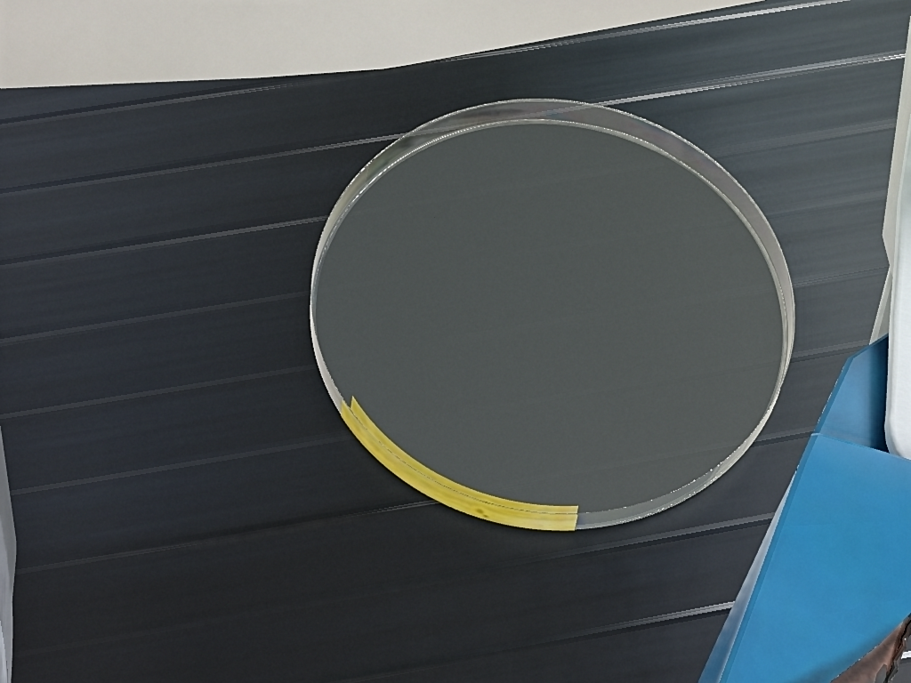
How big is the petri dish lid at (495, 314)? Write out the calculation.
Actual size ~ 9.3 cm
Edges: (310, 314), (795, 314)
Apparent size = 795 - 310 = 485 px
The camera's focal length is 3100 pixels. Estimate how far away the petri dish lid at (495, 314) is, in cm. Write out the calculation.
Depth = focal length * actual size / apparent size = 3100 * 9.3 / 485 = 59.4 cm
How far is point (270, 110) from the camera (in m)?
0.609
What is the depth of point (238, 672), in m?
0.547
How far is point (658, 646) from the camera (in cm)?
55.6
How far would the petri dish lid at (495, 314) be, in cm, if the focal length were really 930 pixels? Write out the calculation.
Depth = focal length * actual size / apparent size = 930 * 9.3 / 485 = 17.8 cm
